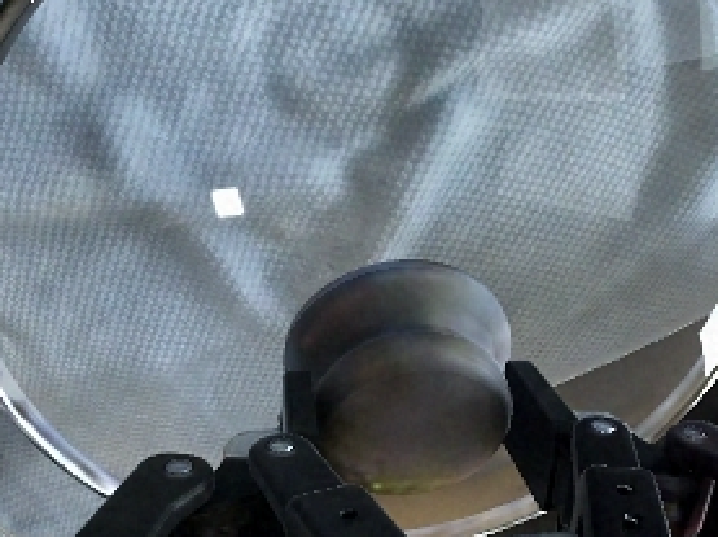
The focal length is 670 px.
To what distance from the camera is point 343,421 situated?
149 millimetres

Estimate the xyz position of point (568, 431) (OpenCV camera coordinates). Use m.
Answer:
(0.043, 0.032, 0.129)

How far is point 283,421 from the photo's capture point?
136 millimetres

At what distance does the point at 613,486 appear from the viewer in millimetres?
94

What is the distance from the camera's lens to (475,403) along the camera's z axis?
0.492 feet

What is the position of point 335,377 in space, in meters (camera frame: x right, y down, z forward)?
(-0.005, 0.024, 0.149)

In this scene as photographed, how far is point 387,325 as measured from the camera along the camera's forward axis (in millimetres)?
158

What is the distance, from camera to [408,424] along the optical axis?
5.90 inches

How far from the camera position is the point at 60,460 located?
22.2 centimetres

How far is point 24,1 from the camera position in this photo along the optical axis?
13.3 centimetres

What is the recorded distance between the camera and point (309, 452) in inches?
4.48
